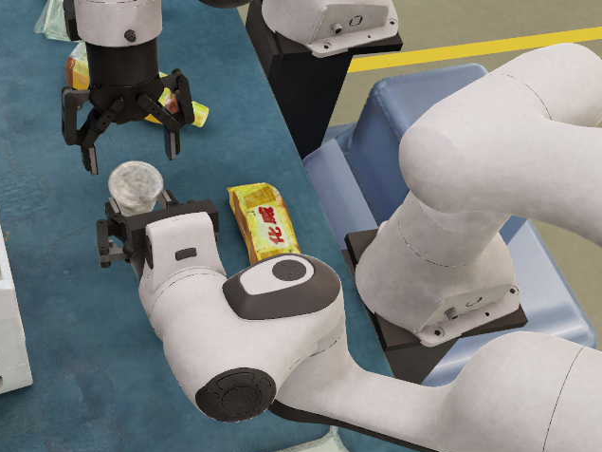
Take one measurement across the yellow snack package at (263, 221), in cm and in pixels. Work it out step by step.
Actual span ≈ 6.9 cm
Edges: (239, 229), (289, 213)
Span in the image = √((289 - 239)² + (229 - 213)²) = 52 px
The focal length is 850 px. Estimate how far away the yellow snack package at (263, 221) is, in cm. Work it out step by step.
Distance from the camera = focal length × actual span / span in the image = 850 × 6.9 / 52 = 112.8 cm
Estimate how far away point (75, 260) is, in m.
1.097
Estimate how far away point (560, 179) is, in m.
0.758
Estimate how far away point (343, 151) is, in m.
1.443
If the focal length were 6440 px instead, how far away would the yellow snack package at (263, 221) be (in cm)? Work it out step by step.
Distance from the camera = focal length × actual span / span in the image = 6440 × 6.9 / 52 = 854.5 cm
